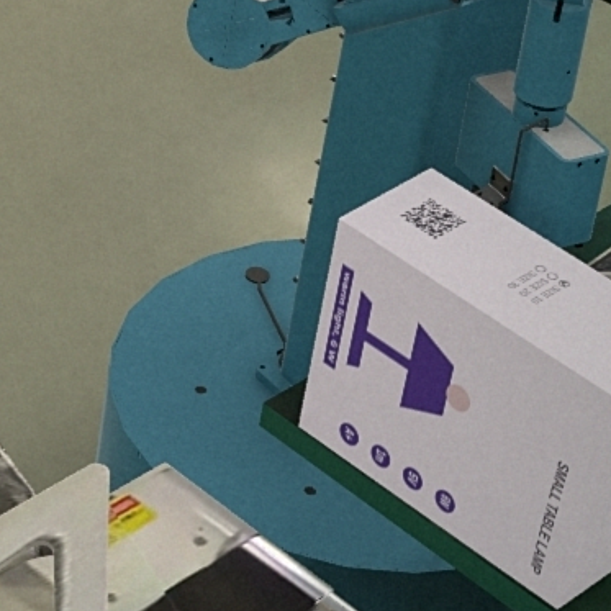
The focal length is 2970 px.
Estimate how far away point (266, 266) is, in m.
3.393
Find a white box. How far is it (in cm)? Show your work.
Pixel: (488, 367)
Edge pixels: (414, 507), (571, 255)
Apparent size = sqrt((571 - 414)**2 + (507 - 255)**2) = 297 px
Physical size ~ 24.0 cm
Distance = focal length * physical size / apparent size = 2970 * 24.0 / 297 = 240.0 cm
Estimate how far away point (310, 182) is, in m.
4.003
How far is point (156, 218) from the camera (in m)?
3.910
